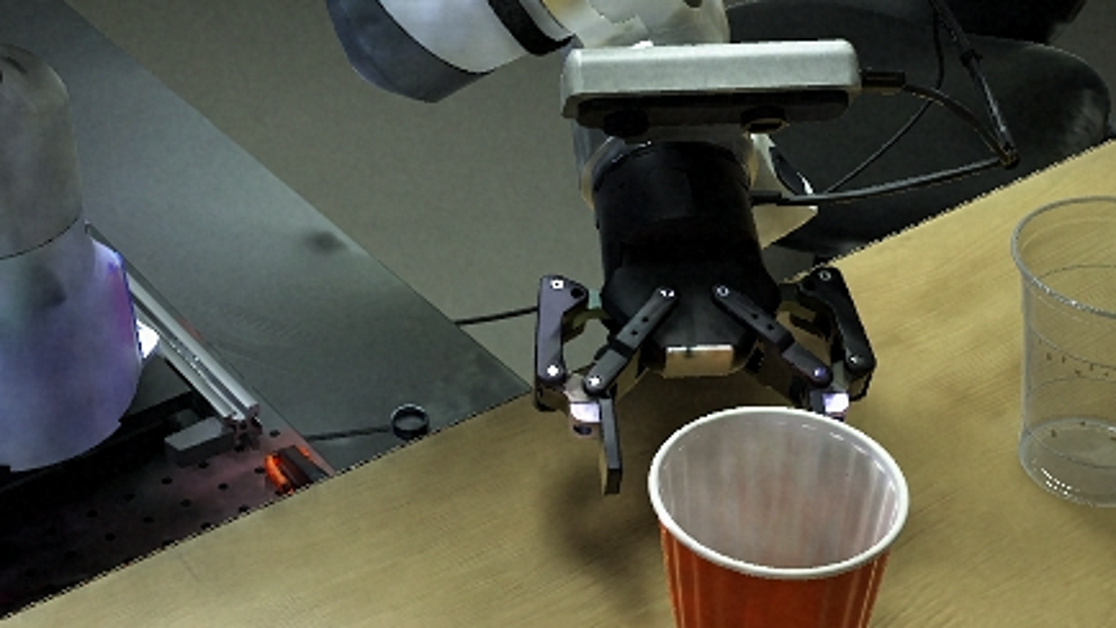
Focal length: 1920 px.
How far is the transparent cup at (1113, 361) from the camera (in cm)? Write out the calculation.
Physical size ≈ 14.3 cm
Opposite edges: (1113, 196), (1113, 506)
Size in pixels = 506 − 196 = 310 px
Depth = focal length × physical size ÷ size in pixels = 1920 × 14.3 ÷ 310 = 88.6 cm
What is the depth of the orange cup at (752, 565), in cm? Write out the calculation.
Physical size ≈ 8.7 cm
Opposite edges: (661, 532), (871, 609)
Size in pixels = √((871 − 661)² + (609 − 532)²) = 224 px
Depth = focal length × physical size ÷ size in pixels = 1920 × 8.7 ÷ 224 = 74.6 cm
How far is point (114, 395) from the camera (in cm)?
117.1
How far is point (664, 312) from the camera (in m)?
0.871
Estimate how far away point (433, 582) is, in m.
0.868
